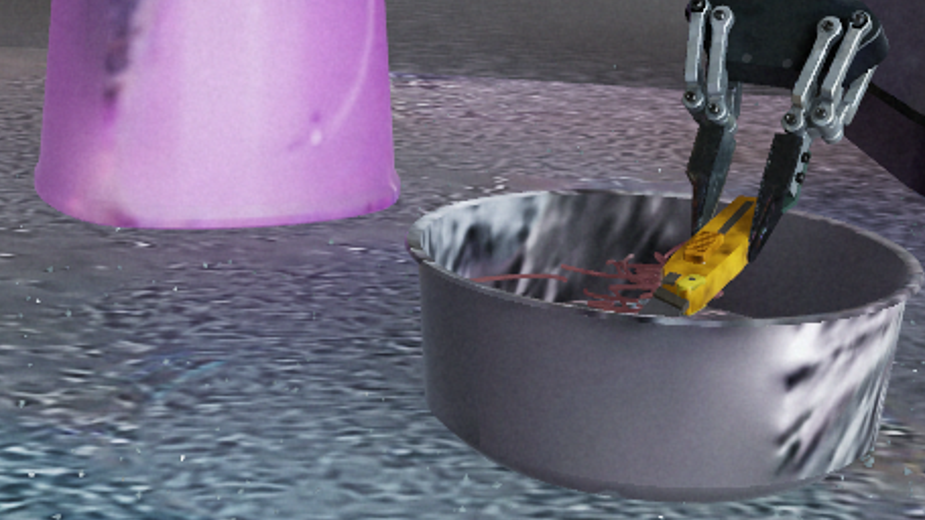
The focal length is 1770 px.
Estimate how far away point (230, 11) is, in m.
1.140
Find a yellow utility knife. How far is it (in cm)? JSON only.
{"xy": [720, 263], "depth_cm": 77.6}
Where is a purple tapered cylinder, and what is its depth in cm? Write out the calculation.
Pixel: (265, 47)
Edges: (48, 41), (385, 41)
Apparent span = 385 - 48 = 337 px
Actual span ≈ 22.8 cm
Depth = focal length * actual span / apparent span = 1770 * 22.8 / 337 = 119.8 cm
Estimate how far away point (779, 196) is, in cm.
79.5
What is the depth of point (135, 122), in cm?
114.7
